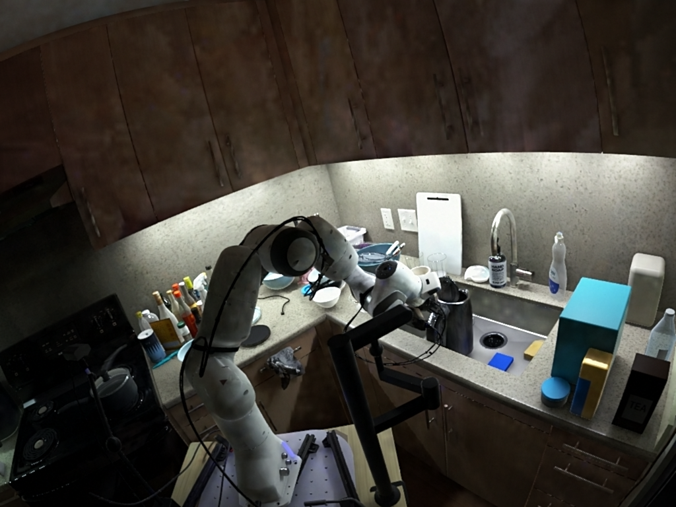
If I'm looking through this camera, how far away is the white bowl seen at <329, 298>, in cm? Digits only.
156

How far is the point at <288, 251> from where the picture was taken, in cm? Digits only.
66

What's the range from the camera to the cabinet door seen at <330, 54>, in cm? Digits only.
122

